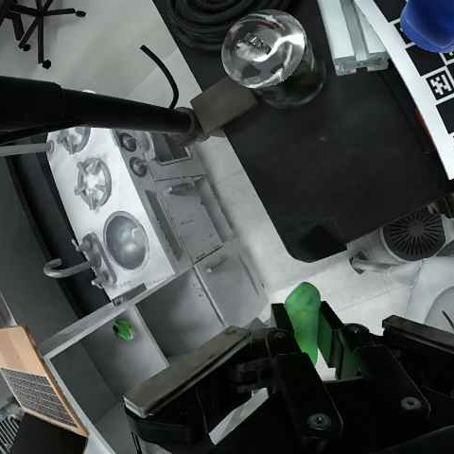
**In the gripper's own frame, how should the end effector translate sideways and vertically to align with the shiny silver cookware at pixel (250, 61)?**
Left 0.027 metres, up 0.153 metres

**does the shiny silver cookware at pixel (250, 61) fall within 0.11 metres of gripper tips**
No

